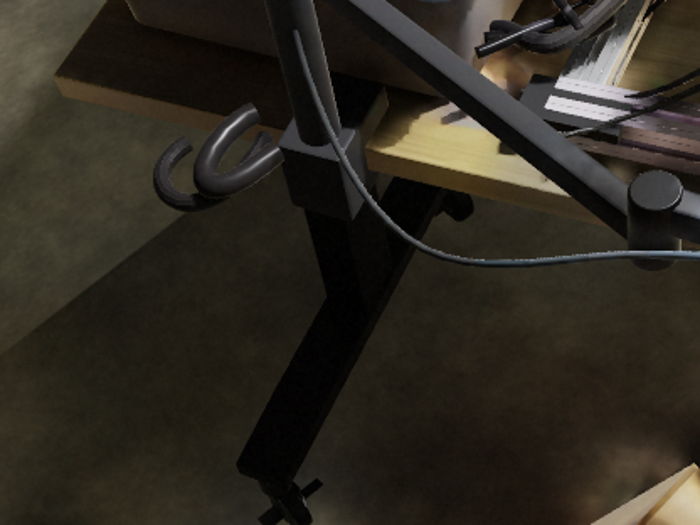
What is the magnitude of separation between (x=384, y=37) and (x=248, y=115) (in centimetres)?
18.0

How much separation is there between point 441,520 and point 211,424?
361 millimetres

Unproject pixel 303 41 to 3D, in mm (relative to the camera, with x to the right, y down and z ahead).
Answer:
(-35, -164, 1120)

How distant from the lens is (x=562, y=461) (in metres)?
1.960

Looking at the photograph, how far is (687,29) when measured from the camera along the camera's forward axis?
4.142ft

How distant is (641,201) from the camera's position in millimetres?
829

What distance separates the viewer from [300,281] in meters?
2.205

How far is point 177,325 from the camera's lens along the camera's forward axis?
2188 mm

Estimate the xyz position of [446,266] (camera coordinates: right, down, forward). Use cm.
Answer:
(14.0, 0.7, 218.3)

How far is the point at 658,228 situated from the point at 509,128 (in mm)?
123

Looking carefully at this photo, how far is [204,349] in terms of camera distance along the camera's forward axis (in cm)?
215.4

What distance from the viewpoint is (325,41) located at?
1.256m

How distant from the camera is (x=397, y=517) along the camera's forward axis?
194.3 centimetres

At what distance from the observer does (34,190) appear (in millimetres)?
2400

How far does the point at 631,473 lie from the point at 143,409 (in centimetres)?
68.1

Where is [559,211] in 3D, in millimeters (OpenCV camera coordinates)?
(164, -40, 1193)
